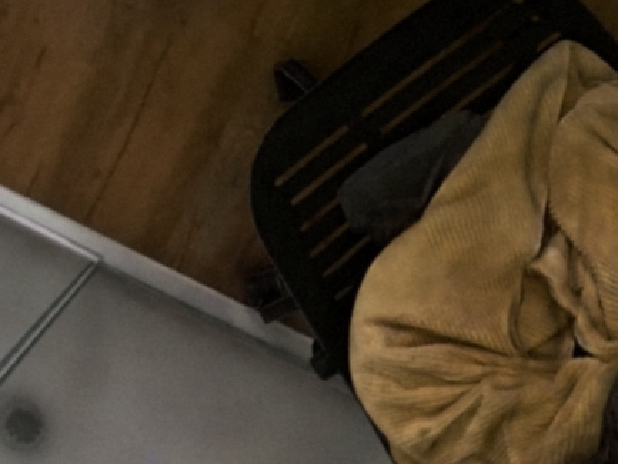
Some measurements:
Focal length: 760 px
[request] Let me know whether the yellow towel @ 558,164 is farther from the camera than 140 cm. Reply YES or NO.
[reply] NO
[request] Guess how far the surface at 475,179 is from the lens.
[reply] 69.9 cm
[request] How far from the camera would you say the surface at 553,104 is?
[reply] 69.0 cm
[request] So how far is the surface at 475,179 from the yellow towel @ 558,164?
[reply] 7.9 cm
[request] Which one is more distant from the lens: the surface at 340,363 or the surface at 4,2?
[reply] the surface at 4,2
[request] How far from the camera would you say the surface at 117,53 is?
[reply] 115.8 cm
